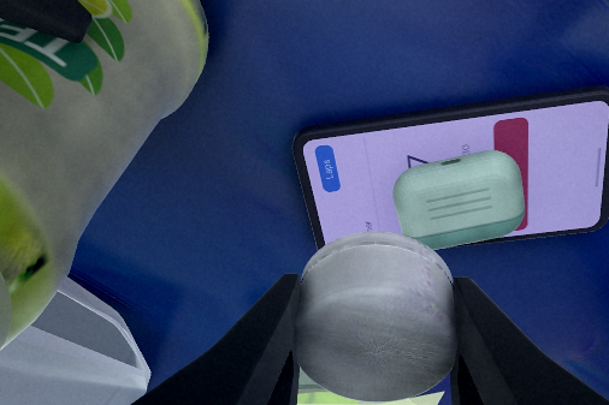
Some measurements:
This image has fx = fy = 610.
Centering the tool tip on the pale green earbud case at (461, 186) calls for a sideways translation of 1.6 inches to the right.
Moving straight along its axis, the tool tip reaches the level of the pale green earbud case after 5.9 inches.
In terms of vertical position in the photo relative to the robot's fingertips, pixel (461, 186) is further up.
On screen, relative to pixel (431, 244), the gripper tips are lower.
